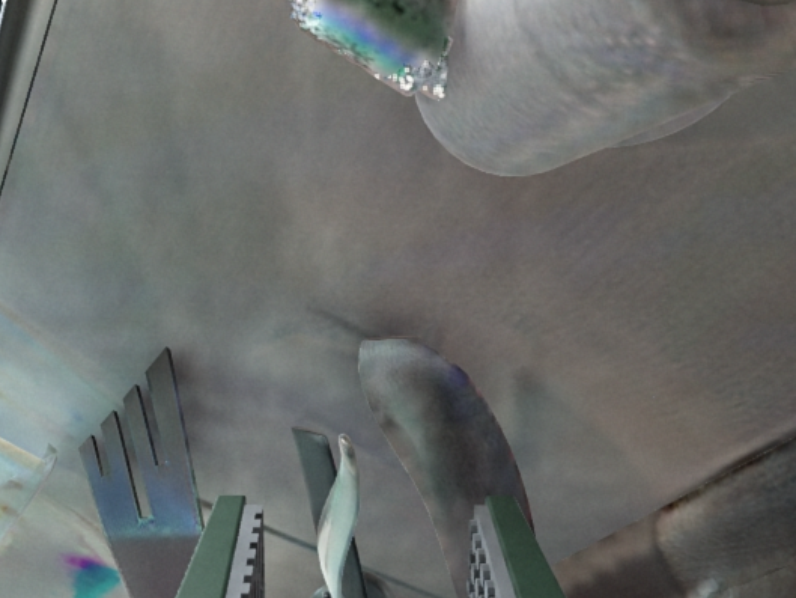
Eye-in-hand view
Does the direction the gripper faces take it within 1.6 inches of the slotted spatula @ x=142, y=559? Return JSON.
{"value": false}
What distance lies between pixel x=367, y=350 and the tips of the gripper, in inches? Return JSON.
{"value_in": 2.6}
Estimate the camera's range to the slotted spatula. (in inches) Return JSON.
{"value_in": 10.3}
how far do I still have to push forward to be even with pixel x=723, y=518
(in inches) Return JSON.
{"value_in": 2.9}
